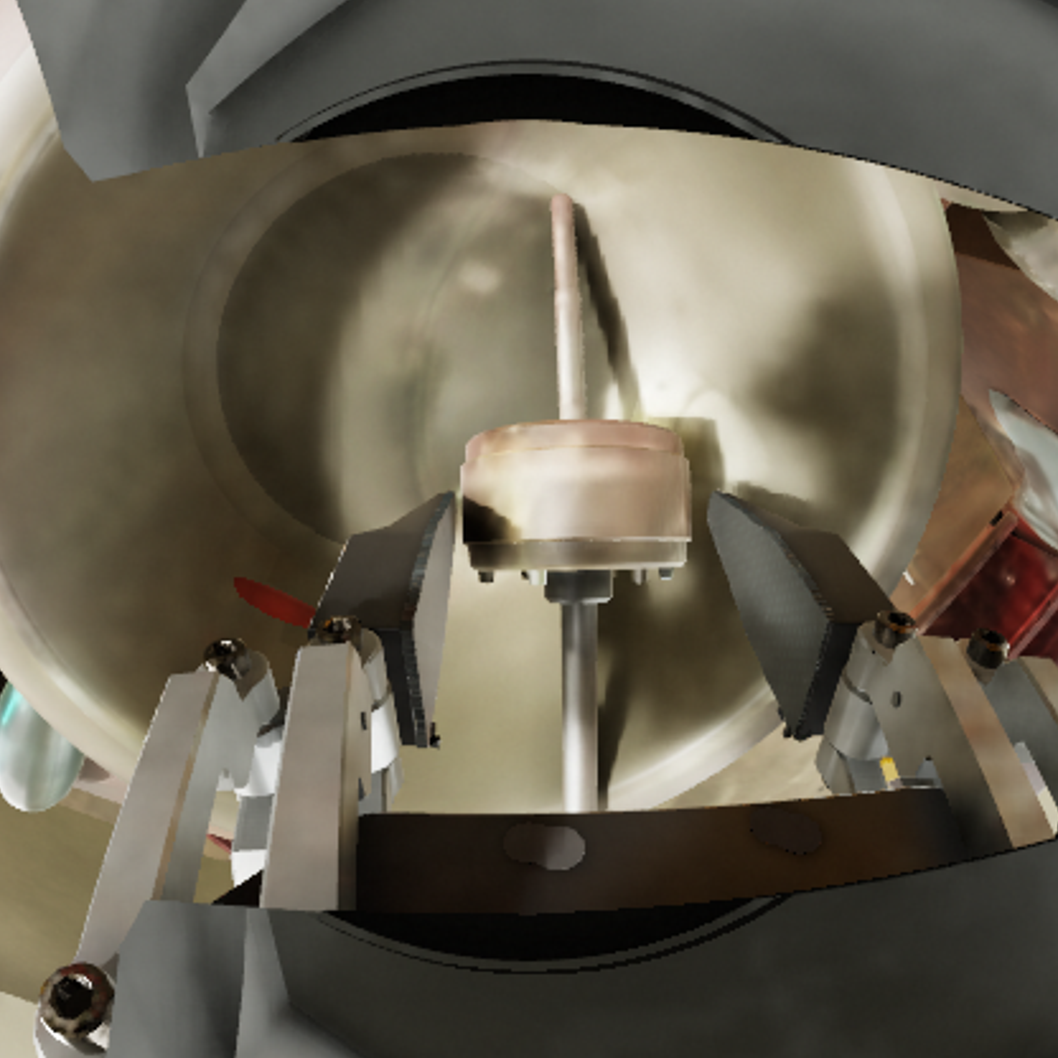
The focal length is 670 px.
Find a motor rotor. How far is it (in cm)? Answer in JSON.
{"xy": [593, 484], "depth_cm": 11.2}
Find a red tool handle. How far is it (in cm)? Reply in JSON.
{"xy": [293, 606], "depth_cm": 16.2}
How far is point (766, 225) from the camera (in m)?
0.11
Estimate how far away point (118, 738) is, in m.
0.11
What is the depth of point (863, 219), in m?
0.08
